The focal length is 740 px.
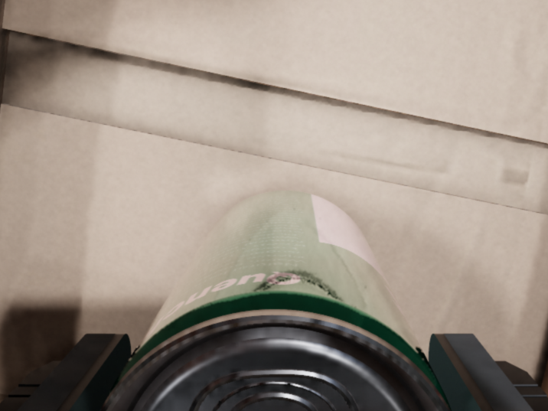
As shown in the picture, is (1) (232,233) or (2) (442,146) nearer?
(1) (232,233)

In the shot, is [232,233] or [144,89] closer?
[232,233]

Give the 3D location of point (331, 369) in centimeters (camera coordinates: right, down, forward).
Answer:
(0.8, 2.2, 9.8)

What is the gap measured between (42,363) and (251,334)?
15.3 centimetres

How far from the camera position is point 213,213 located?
8.83 inches

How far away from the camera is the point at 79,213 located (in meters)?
0.223

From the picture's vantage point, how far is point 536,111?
0.735 feet

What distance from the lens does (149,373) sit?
99 mm

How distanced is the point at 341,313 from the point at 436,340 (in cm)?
3.0

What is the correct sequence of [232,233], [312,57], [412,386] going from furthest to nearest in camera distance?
1. [312,57]
2. [232,233]
3. [412,386]

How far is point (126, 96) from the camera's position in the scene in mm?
223

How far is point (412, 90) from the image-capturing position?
0.221m

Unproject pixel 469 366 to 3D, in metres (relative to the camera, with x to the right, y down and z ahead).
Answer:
(0.029, 0.024, 0.109)

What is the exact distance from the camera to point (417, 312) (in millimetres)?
231

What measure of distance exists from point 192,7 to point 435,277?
0.359 ft

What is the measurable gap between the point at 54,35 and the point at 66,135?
29mm

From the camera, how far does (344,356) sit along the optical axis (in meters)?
0.098

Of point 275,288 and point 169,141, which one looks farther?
point 169,141

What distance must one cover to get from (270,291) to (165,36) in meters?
0.132

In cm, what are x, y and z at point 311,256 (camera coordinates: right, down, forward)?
(0.6, 0.9, 12.7)

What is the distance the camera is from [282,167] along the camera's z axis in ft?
0.731

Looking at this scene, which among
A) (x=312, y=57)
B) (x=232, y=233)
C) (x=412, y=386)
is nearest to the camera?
(x=412, y=386)
